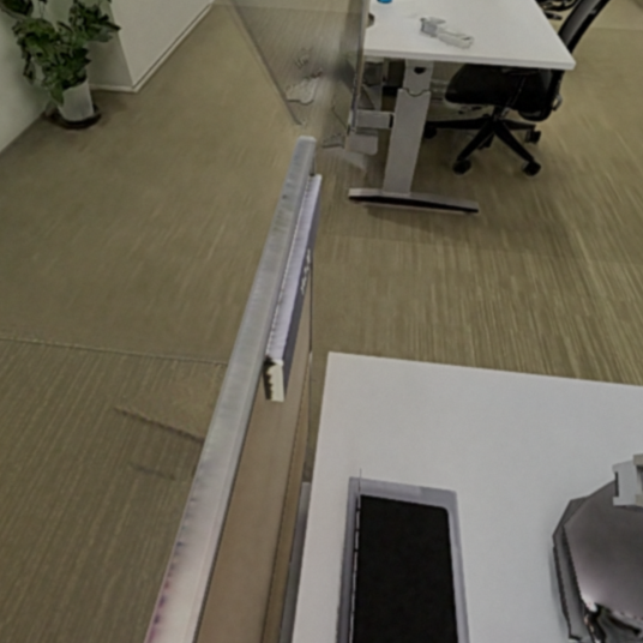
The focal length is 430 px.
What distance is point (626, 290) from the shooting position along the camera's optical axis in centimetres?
187.5

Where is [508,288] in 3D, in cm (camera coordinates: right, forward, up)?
(79.5, 186.3, 14.4)

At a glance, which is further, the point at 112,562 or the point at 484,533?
the point at 112,562

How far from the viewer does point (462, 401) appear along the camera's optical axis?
662mm

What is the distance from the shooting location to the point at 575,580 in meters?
0.483

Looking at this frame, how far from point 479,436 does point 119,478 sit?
113.7 cm

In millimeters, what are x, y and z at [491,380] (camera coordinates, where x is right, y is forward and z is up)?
(264, 686, -91)

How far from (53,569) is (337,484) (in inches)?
41.40

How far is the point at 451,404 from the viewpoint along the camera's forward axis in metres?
0.658

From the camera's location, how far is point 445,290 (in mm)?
1844

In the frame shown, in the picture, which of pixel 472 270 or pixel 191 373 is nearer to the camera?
pixel 191 373

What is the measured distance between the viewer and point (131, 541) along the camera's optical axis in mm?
1229

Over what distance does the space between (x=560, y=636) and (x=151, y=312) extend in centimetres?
159.6

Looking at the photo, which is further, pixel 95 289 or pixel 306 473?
pixel 95 289

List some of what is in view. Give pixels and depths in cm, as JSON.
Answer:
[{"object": "blue room number plate", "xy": [305, 229], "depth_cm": 36.2}]

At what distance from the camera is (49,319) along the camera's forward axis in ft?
5.539

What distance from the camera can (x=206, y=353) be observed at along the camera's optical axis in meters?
1.616

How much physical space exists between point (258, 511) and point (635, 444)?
0.567 m
